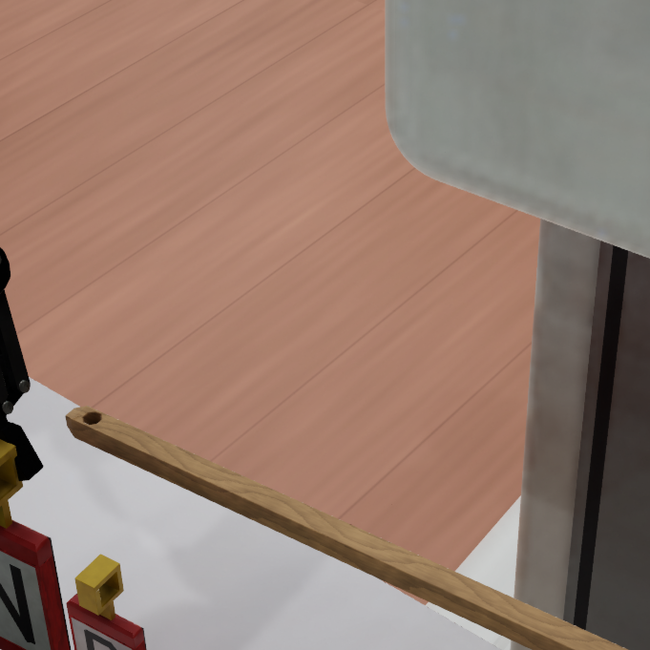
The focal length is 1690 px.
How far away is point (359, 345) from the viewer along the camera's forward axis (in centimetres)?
225.2

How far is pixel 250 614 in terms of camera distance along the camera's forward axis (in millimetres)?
901

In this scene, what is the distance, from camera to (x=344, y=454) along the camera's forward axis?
6.837 feet

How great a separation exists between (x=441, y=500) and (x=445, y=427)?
13.2cm

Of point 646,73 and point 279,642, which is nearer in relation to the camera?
point 646,73

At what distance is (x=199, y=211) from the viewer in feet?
8.220

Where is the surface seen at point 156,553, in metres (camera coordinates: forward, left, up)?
(0.939, 0.094, -0.126)

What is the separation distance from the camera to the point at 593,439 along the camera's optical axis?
1.101m

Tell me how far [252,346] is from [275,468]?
0.783ft

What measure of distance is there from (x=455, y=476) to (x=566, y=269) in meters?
1.031

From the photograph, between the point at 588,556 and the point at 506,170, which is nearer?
the point at 506,170

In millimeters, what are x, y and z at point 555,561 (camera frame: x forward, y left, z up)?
(1193, -163, -168)

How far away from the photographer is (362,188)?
2.543 m

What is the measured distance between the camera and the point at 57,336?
2.282 meters

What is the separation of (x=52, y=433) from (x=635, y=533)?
393 millimetres

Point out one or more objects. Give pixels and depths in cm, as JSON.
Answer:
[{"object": "bar", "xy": [303, 523], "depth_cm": 55.7}]

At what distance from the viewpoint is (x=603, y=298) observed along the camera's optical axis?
103.1cm
